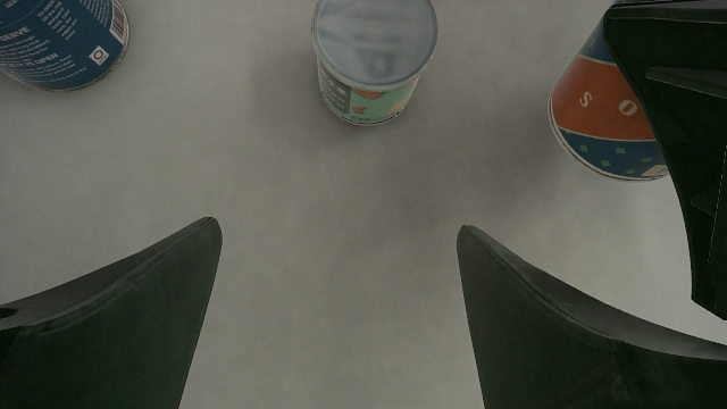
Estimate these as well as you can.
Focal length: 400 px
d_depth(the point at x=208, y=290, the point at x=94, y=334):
0.058 meters.
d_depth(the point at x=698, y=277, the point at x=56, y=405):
0.076 meters.
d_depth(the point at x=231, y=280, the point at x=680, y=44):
0.109 meters.
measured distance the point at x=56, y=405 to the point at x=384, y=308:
0.203 meters.
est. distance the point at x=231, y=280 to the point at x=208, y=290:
0.124 meters.
